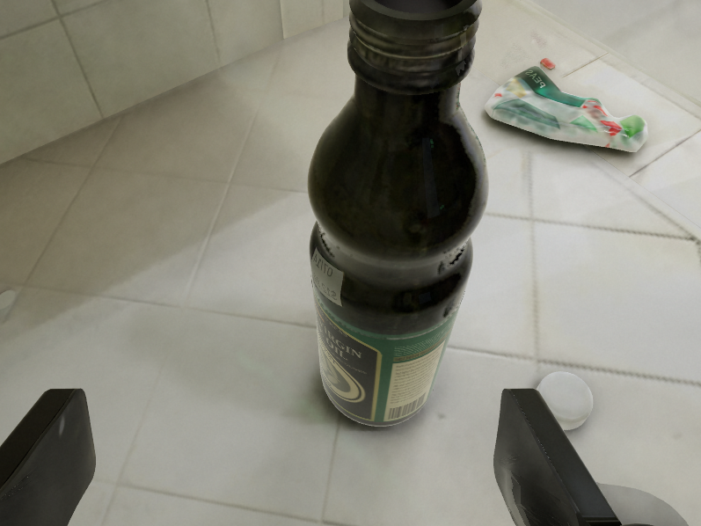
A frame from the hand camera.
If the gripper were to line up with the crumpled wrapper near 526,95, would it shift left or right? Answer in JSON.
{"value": "right"}
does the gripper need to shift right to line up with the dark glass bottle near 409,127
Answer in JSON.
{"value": true}
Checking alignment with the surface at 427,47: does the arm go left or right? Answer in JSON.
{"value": "right"}
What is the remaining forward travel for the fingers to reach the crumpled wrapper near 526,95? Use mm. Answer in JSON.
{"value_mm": 359}
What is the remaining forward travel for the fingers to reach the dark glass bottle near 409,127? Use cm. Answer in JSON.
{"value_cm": 5.2}
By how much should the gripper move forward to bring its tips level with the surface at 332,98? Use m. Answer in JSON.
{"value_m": 0.390}
